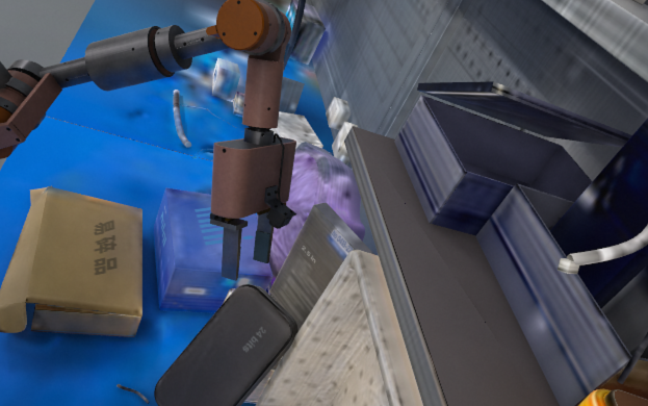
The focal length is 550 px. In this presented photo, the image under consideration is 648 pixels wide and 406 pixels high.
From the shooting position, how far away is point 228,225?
0.65 metres

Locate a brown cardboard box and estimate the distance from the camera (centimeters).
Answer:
(55, 247), 81.7 centimeters

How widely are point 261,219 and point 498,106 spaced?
0.35 metres

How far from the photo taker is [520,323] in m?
0.45

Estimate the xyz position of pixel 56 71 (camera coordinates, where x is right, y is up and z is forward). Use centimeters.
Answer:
(-33.4, 16.4, 68.4)

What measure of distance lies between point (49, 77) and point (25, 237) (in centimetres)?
28.6

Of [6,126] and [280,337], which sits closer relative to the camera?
[6,126]

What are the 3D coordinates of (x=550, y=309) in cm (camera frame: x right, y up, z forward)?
(17.5, -8.3, 42.6)

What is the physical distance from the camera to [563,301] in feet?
1.37

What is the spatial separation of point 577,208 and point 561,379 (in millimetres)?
173

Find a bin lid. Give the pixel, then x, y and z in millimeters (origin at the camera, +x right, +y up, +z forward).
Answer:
(517, 108), at (180, 88, 517)

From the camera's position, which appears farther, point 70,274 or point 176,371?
point 70,274

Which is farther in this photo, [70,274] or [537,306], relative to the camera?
[70,274]

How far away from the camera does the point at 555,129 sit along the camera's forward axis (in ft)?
1.90

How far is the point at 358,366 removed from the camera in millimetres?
723

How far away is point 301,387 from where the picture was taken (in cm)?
77.5

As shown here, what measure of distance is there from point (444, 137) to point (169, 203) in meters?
0.56

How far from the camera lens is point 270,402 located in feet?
2.59

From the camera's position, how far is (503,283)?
483mm

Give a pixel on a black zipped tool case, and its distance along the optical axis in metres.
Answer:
(250,337), 0.727 metres
